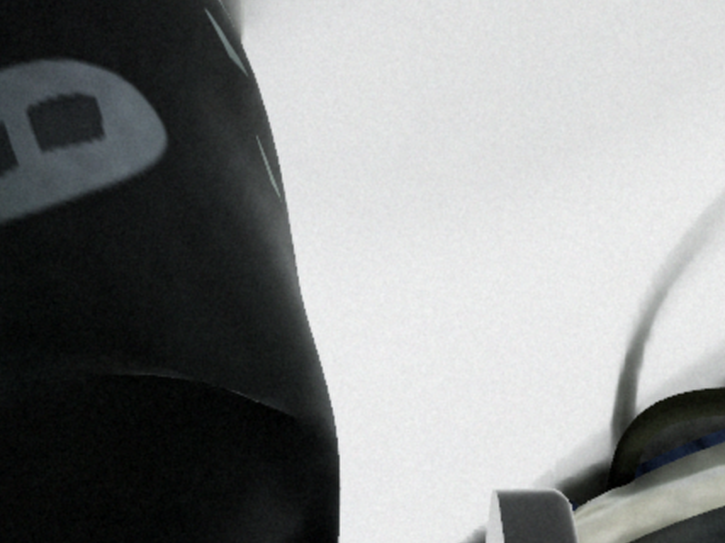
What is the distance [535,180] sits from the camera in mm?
221

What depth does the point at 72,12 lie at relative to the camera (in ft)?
0.35

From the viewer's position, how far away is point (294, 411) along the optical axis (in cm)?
9.6

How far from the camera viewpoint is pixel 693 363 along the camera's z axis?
0.25 m

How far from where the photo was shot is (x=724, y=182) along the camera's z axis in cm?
23.1

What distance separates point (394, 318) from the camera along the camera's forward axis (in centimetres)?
22.7

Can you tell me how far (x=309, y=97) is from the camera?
20.1cm
